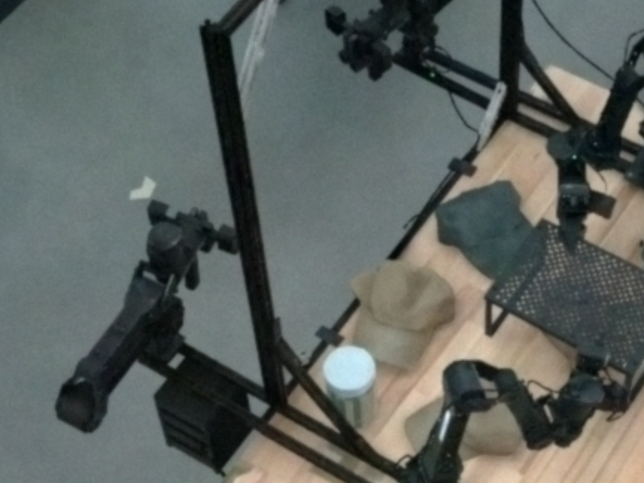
> What's the range from the camera to the beige hat seen at column 415, row 300? Use meters. Roughly is fine.
3.3 m.
> What distance separates the point at column 595, row 139 from the beige hat seen at column 415, row 300? Use meters. Roughly is fine.
0.5 m.
> Find which of the point at column 491, row 146 and the point at column 443, row 143 lies farther from the camera.
The point at column 443, row 143.
> depth of the point at column 122, row 362
Use meters. Roughly is fine.
3.1 m.
> Check which of the point at column 406, row 118 and the point at column 494, row 242 is farther from the camera.
The point at column 406, row 118.
> How far off is the point at column 634, row 446 from whoever took this picture? Use meters. Roughly is fine.
3.1 m.
